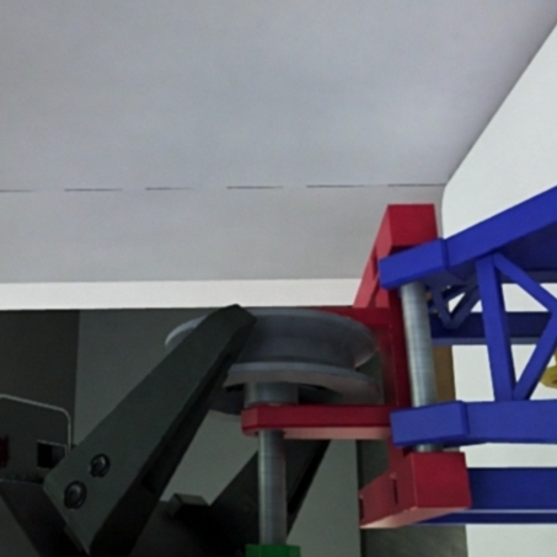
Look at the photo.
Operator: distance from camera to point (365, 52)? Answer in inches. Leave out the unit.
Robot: 20.4
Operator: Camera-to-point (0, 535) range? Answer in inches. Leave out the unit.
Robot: 6.5
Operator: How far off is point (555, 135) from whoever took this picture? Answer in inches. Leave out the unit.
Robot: 19.3
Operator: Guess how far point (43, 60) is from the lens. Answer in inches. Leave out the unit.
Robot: 20.2
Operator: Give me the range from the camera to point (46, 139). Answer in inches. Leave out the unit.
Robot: 25.0
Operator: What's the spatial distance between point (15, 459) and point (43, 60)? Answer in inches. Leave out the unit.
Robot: 14.8
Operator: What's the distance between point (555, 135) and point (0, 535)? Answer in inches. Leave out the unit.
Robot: 18.1
